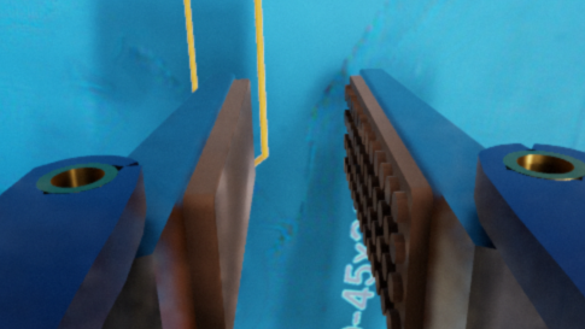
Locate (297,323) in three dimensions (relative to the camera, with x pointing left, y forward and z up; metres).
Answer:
(-0.001, 0.154, -0.046)

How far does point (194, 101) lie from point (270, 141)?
0.055 meters

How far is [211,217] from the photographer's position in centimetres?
5.0

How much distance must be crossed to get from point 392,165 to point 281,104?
73mm

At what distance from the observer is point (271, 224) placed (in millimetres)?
142

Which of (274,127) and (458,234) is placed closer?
(458,234)

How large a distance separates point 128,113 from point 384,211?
8.8 cm

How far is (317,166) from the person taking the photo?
136 millimetres

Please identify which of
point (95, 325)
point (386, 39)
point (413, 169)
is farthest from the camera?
point (386, 39)

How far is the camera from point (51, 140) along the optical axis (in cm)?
13.2

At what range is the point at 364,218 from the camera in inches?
3.12

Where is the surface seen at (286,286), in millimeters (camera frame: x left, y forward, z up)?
(2, 149, -35)

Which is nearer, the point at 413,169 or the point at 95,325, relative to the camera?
the point at 95,325

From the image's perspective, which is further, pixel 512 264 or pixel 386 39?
pixel 386 39

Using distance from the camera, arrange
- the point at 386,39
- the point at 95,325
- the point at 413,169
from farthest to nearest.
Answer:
the point at 386,39 > the point at 413,169 > the point at 95,325

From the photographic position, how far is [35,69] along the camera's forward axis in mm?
126

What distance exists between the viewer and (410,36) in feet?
0.407

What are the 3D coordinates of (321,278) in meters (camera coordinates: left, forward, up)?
(-0.008, 0.148, -0.032)

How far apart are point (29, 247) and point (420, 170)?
3.8cm

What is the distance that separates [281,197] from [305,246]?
1.6 cm

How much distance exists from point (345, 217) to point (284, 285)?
27 millimetres

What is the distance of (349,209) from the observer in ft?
0.460

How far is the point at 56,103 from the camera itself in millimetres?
129
